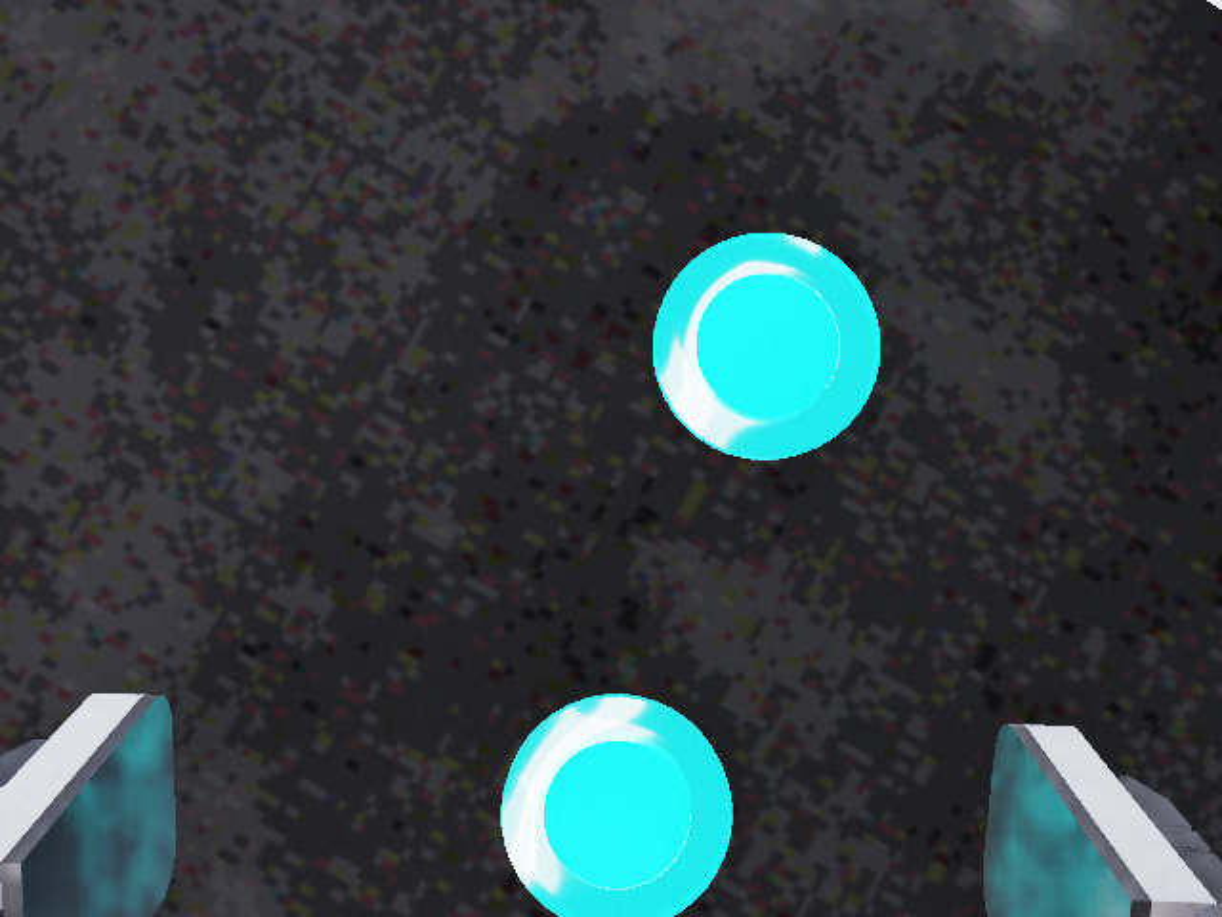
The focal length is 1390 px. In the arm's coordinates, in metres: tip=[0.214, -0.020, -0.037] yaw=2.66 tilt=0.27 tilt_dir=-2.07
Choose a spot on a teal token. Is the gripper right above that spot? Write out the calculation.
Teal token: pixel (623, 807)
Spot straight below the gripper: (583, 742)
Error right in the picture ≈ 0.005 m
Error up in the picture ≈ -0.008 m
Picture right, in the arm's axes = (cos(yaw), sin(yaw)) = (cos(2.66), sin(2.66)) = (-0.886, 0.463)
Picture up, in the arm's axes = (-sin(yaw), cos(yaw)) = (-0.463, -0.886)
Move = error right × picture right + error up × picture up = 0.005 × (-0.886, 0.463) + (-0.008) × (-0.463, -0.886) = (-0.001, 0.009) m
Goal = tip + move = (0.214, -0.020) + (-0.001, 0.009) = (0.213, -0.011) m
Length of the move = √((-0.001)² + 0.009²) = 0.009 m
Lined up (within 0.02 m)? 0.009 < 0.02, so yes
